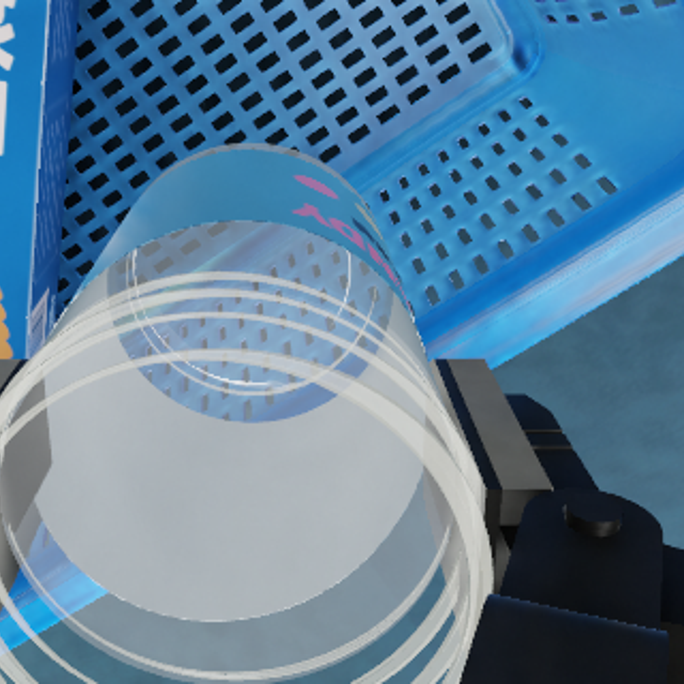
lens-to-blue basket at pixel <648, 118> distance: 254 mm
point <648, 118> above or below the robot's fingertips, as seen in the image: Above
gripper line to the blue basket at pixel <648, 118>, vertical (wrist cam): Up: 21 mm
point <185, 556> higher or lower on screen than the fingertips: Lower
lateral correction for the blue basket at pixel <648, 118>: Right: 104 mm
